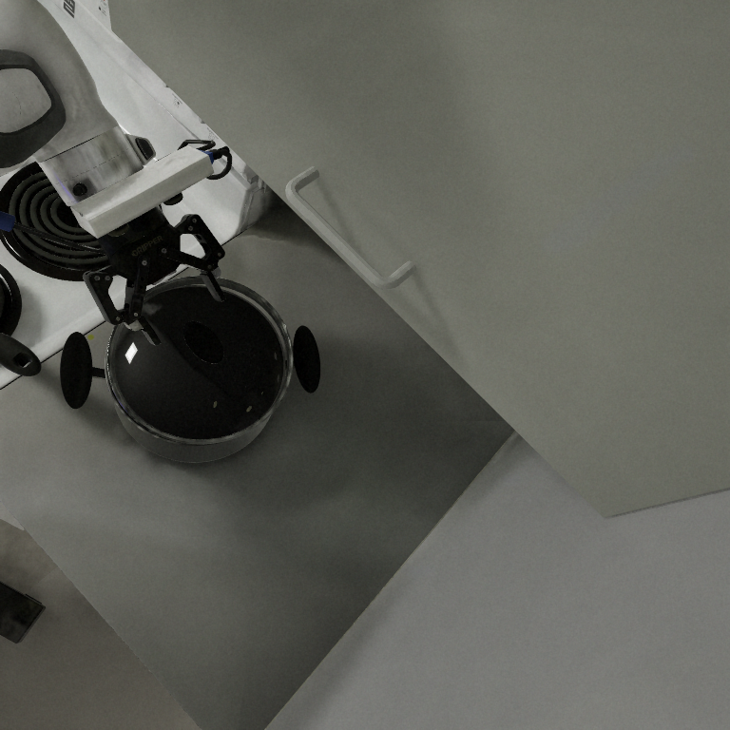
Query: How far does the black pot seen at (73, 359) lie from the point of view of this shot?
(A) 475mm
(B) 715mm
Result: (B)
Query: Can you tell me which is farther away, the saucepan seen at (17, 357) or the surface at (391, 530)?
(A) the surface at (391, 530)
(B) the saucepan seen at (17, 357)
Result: (A)
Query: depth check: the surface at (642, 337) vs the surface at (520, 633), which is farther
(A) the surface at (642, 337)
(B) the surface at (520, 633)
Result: (B)
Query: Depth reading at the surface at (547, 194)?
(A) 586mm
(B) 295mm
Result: (B)
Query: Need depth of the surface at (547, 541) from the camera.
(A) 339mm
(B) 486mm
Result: (B)
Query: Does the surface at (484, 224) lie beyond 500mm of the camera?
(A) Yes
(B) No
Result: (B)
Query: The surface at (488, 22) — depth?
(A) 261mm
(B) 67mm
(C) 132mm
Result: (A)
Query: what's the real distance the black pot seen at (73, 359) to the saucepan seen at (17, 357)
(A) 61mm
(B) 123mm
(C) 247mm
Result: (A)
